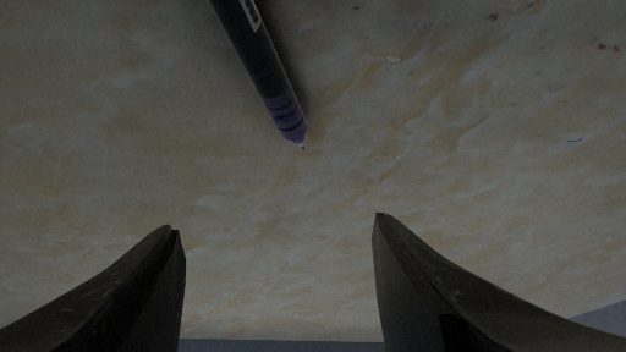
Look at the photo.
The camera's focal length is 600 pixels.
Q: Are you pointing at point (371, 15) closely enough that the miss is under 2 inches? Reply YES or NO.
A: YES
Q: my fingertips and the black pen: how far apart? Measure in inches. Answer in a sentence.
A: The distance separating the black pen from the fingertips is 1.7 inches.
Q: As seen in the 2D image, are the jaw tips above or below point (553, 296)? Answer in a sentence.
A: In the 2D image, the jaw tips are above point (553, 296).
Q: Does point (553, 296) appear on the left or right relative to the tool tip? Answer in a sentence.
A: Relative to my fingers, point (553, 296) is on my right.
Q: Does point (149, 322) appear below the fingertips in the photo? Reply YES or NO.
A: YES.
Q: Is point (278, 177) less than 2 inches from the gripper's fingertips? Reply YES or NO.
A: NO
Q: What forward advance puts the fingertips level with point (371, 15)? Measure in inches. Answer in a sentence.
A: In the pointing direction, the distance still to close between the jaws and point (371, 15) is 2.1 inches.
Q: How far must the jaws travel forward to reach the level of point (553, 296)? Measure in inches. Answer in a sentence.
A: Measured along the approach axis, the fingertips are short of point (553, 296) by 5.5 inches.
